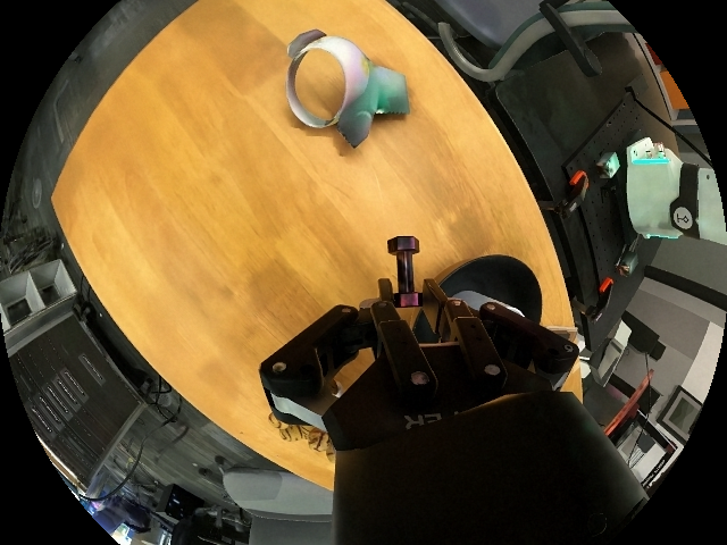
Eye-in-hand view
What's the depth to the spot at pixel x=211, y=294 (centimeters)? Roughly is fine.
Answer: 26 cm
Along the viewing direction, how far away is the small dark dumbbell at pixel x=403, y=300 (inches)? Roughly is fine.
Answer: 6 in
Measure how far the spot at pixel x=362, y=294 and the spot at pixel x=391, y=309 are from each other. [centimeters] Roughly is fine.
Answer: 17 cm
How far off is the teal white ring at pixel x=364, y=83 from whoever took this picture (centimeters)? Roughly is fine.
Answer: 19 cm
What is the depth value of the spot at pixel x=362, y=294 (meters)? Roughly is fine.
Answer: 0.28 m
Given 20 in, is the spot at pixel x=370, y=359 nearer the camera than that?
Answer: yes
